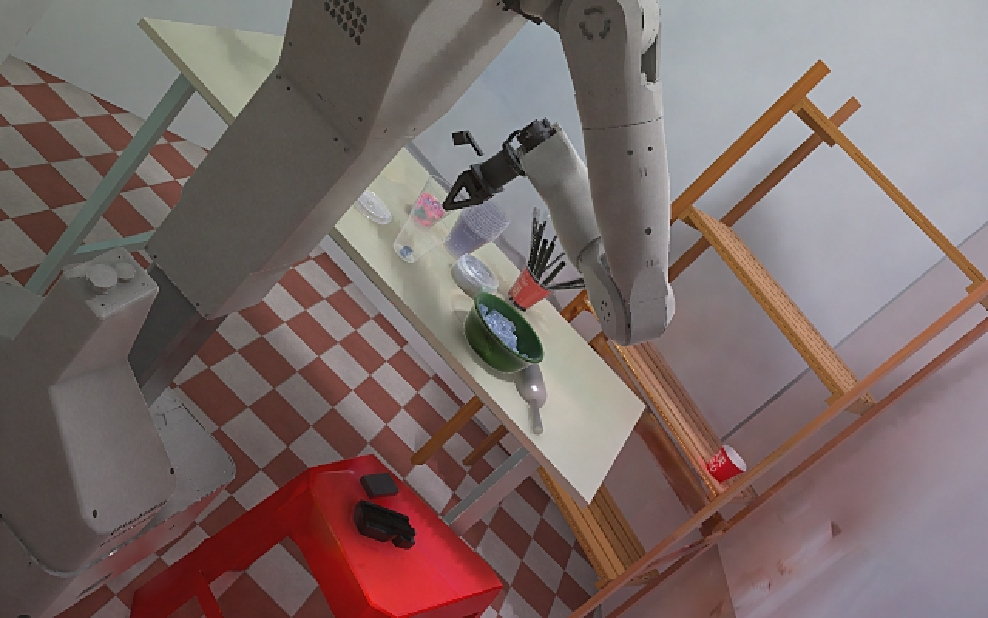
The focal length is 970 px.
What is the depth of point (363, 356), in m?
3.04
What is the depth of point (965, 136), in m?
2.65
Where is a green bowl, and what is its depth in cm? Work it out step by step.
Pixel: (491, 353)
Opposite edges: (471, 307), (529, 365)
Size in the image = √((529 − 471)² + (365 − 307)²) = 82 px
Real size ≈ 15.1 cm
Distance from the camera = focal length × real size / size in the image = 970 × 15.1 / 82 = 178.6 cm
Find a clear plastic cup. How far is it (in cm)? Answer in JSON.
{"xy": [422, 230], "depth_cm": 181.5}
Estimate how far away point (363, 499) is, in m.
1.73
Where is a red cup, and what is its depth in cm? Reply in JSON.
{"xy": [723, 465], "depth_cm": 226.8}
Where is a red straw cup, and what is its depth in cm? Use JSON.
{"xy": [530, 292], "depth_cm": 207.2}
